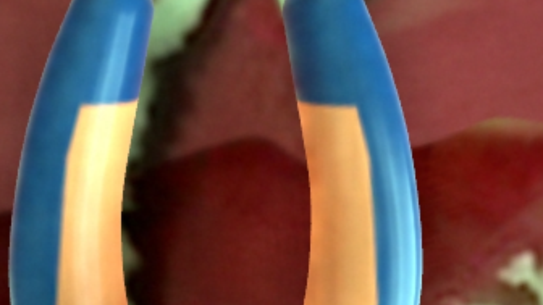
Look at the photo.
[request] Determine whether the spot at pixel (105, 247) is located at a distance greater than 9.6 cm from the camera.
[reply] No
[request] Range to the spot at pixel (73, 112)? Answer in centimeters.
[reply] 6.0 cm
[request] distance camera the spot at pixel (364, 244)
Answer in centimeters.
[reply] 6.8 cm
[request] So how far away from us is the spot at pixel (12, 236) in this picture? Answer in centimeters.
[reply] 6.5 cm
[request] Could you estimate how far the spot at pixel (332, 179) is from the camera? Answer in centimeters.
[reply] 6.9 cm
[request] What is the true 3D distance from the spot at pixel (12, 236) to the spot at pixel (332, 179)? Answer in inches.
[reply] 1.7 in
